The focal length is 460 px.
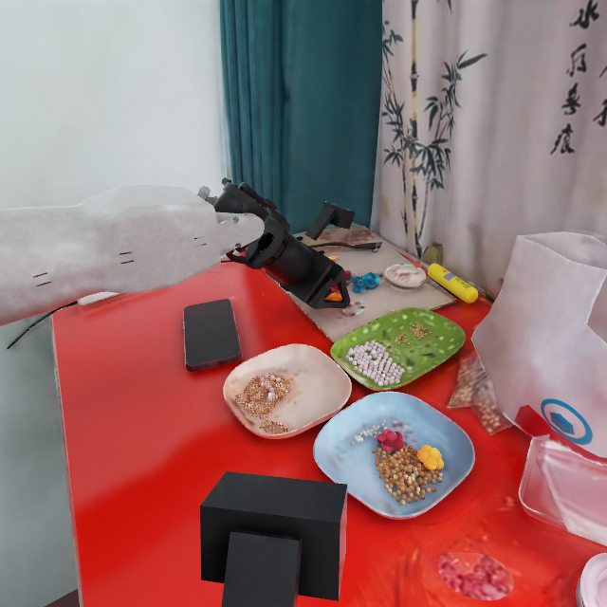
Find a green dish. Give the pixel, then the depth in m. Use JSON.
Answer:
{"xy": [445, 341], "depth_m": 0.605}

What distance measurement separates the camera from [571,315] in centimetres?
42.4

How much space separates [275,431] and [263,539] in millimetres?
376

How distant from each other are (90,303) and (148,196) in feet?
1.167

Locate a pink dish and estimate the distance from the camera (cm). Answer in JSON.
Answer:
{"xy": [328, 378], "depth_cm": 55.4}

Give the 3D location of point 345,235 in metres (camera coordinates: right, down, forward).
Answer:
(0.084, -0.135, 0.912)

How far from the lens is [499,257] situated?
2.096 ft

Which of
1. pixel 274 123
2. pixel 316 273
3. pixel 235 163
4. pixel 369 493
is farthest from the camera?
pixel 235 163

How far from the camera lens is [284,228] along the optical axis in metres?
0.563

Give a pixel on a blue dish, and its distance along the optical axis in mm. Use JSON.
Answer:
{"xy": [409, 417], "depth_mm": 494}

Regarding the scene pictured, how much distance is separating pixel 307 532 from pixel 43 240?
1.235 feet

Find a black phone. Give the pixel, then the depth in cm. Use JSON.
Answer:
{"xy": [212, 348], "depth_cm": 61.6}

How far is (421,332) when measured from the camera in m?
0.624

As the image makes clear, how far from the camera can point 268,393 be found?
0.543m

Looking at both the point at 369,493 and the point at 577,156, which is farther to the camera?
the point at 577,156

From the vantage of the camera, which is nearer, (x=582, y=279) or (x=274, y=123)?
(x=582, y=279)

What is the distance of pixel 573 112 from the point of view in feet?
1.548

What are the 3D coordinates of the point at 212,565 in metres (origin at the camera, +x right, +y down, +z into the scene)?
(-0.027, 0.079, 0.138)

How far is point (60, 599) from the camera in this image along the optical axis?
1079 mm

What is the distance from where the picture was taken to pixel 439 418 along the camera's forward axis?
47.1 centimetres

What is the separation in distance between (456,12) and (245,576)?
0.655 meters
